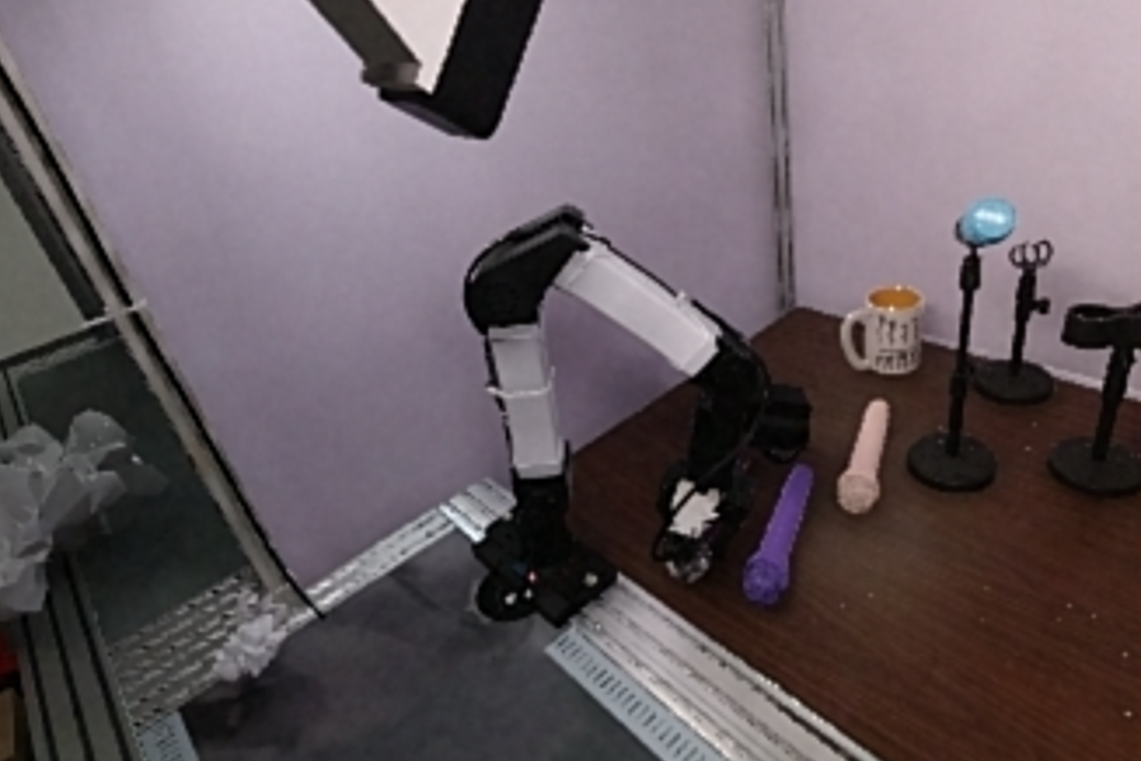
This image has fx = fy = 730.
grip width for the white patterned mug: 0.119 metres
